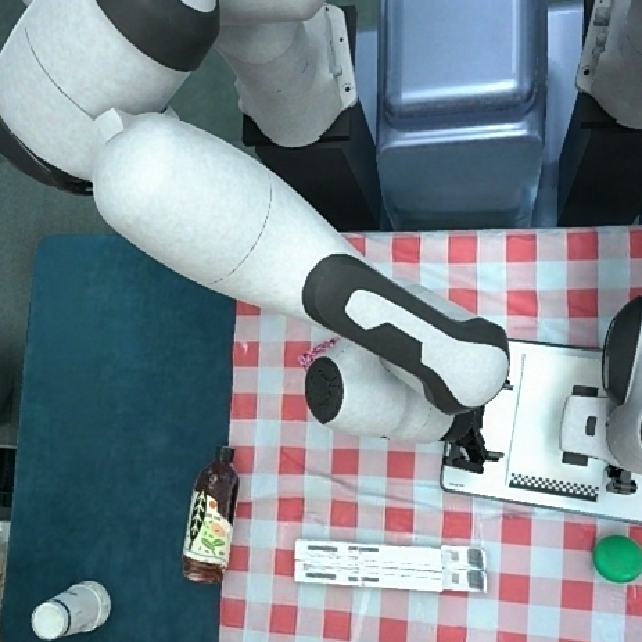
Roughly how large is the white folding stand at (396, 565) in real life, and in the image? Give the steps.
True size ≈ 27.4 cm
Edge pixels: (295, 561), (485, 570)
Apparent size = √((485 − 295)² + (570 − 561)²) = 190 px
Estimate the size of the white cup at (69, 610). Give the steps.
True size ≈ 10.9 cm
Edge pixels: (32, 619), (103, 602)
Apparent size = √((103 − 32)² + (619 − 602)²) = 73 px
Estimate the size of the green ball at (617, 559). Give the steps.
True size ≈ 6.1 cm
Edge pixels: (601, 576), (635, 542)
Apparent size = √((635 − 601)² + (576 − 542)²) = 48 px
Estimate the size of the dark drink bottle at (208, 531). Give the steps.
True size ≈ 18.0 cm
Edge pixels: (201, 582), (220, 459)
Apparent size = √((220 − 201)² + (582 − 459)²) = 124 px
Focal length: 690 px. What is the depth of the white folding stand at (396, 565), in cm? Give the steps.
Depth = focal length × true size / apparent size = 690 × 27.4 / 190 = 99.5 cm
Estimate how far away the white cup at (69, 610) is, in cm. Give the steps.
Depth = focal length × true size / apparent size = 690 × 10.9 / 73 = 103.0 cm
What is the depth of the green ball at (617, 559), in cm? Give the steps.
Depth = focal length × true size / apparent size = 690 × 6.1 / 48 = 87.7 cm
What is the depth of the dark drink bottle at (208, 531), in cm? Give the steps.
Depth = focal length × true size / apparent size = 690 × 18.0 / 124 = 100.2 cm
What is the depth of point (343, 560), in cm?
101.7
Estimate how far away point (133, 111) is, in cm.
50.8
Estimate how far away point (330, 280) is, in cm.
55.5
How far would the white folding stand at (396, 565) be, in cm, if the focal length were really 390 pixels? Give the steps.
Depth = focal length × true size / apparent size = 390 × 27.4 / 190 = 56.2 cm
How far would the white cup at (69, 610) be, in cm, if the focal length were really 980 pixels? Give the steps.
Depth = focal length × true size / apparent size = 980 × 10.9 / 73 = 146.3 cm
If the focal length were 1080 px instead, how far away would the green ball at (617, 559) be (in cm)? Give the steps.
Depth = focal length × true size / apparent size = 1080 × 6.1 / 48 = 137.2 cm
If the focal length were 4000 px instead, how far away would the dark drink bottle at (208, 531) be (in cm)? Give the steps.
Depth = focal length × true size / apparent size = 4000 × 18.0 / 124 = 580.6 cm
